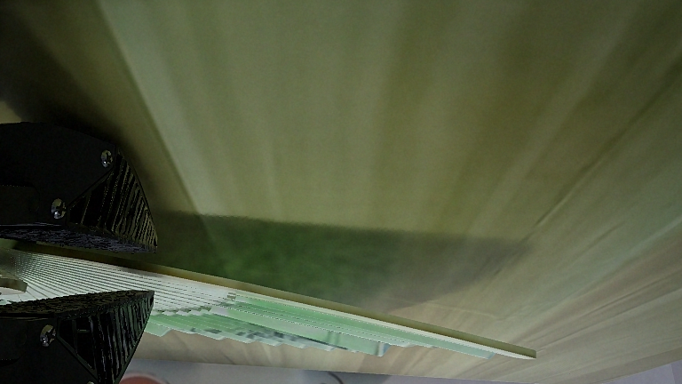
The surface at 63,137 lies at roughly one hundred twenty-nine millimetres from the camera.
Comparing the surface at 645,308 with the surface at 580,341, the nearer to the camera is the surface at 645,308.
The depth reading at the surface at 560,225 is one hundred ninety-six millimetres.
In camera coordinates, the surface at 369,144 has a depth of one hundred fifty-four millimetres.
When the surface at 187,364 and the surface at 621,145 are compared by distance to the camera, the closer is the surface at 621,145.
